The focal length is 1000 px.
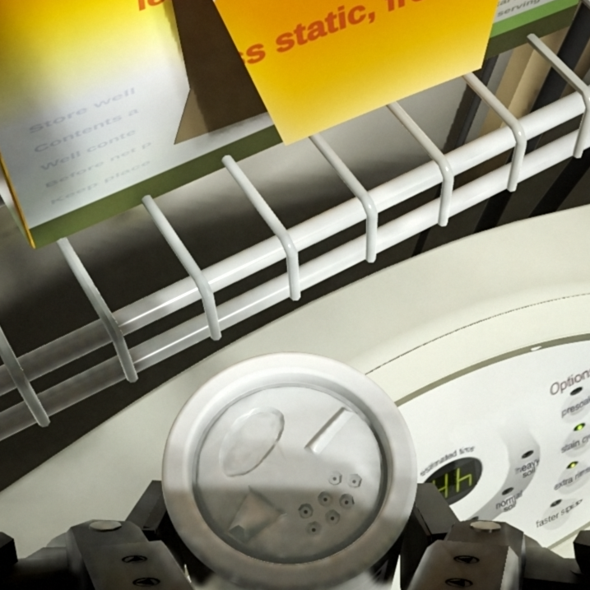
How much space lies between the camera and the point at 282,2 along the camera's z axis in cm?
20.8

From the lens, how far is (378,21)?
0.732 ft

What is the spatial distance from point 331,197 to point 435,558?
0.789 m

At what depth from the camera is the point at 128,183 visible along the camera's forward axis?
0.847 ft

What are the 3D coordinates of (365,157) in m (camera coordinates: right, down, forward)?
(0.062, -0.121, 0.884)

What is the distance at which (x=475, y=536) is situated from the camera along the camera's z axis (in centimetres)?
14.7

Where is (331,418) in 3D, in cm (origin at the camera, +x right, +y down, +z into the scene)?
(0.6, 2.0, 16.7)

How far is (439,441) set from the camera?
1.444 feet

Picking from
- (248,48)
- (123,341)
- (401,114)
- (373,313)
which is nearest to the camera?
(248,48)

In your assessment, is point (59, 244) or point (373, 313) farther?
point (373, 313)

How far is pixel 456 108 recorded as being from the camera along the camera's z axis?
0.905 metres

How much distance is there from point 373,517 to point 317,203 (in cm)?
75.0

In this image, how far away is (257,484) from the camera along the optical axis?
6.32 inches

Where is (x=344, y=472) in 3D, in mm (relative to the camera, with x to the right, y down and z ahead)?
(8, 29, 162)

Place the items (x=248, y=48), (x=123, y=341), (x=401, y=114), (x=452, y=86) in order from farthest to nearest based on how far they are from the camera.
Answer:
(x=452, y=86)
(x=401, y=114)
(x=123, y=341)
(x=248, y=48)

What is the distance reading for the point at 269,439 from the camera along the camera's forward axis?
16.6cm

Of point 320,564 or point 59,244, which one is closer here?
point 320,564

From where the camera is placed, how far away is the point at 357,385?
167 millimetres

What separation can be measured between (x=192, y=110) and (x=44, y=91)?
1.73 inches

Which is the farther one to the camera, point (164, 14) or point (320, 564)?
point (164, 14)

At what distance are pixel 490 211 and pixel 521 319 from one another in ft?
1.490

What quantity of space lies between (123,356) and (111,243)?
0.541m

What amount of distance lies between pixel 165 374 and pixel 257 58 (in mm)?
809
